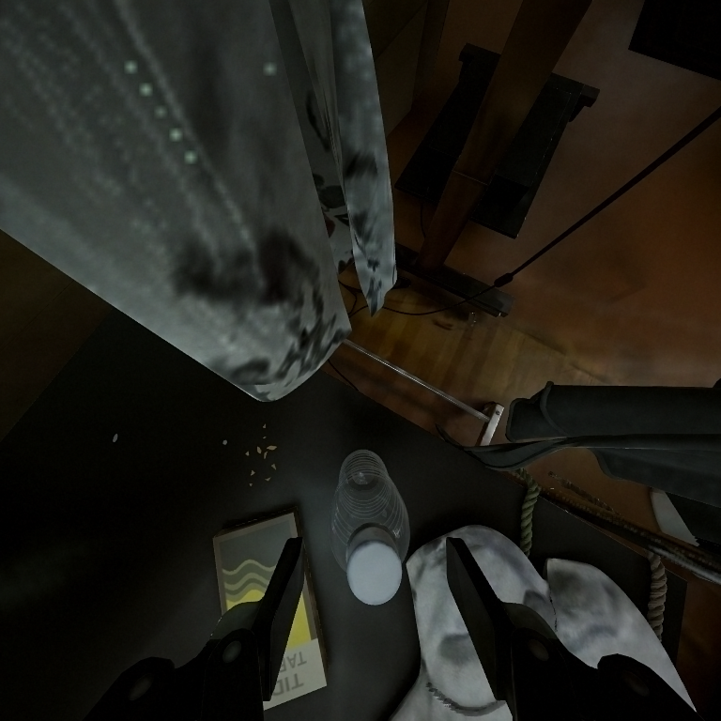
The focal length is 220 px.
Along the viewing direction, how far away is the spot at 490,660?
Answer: Around 6.8 centimetres.
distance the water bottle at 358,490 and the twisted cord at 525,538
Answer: Best guess: 28.4 centimetres.
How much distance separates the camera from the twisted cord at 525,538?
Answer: About 28.5 centimetres.
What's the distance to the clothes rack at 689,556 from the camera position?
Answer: Roughly 21.7 centimetres from the viewpoint.
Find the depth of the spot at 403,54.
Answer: It's roughly 83.3 centimetres from the lens.
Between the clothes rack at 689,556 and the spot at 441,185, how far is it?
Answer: They're about 103.6 centimetres apart.
